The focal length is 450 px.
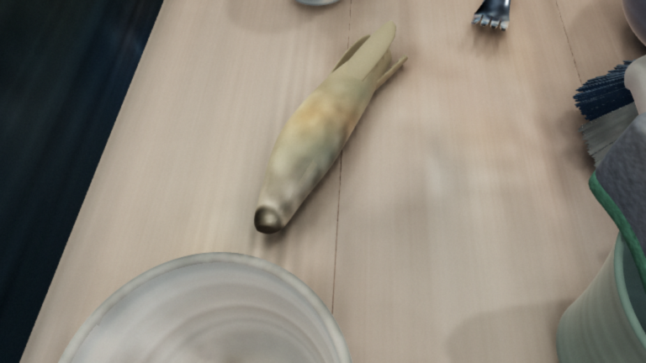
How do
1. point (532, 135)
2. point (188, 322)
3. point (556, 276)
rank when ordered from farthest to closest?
point (532, 135), point (556, 276), point (188, 322)

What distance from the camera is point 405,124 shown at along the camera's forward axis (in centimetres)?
27.8

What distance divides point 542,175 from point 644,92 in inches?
2.45

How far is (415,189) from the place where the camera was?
253 mm

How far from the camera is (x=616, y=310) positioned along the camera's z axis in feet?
0.45

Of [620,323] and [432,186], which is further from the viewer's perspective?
[432,186]

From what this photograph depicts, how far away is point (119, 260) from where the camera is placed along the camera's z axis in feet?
0.79

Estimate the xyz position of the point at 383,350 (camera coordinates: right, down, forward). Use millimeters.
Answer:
(28, 78, 208)

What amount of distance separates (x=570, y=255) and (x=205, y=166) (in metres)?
0.20

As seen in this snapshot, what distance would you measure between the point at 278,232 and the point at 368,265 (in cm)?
5.1

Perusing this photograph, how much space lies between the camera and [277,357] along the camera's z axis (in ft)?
0.68

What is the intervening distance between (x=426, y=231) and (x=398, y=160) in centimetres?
4.7

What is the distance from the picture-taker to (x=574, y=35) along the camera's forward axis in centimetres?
31.2

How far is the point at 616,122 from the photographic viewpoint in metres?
0.23

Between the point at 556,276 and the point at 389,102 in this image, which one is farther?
the point at 389,102

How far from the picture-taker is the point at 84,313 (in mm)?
225

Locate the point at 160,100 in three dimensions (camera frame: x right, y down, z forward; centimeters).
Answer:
(-10.8, -5.4, 30.0)
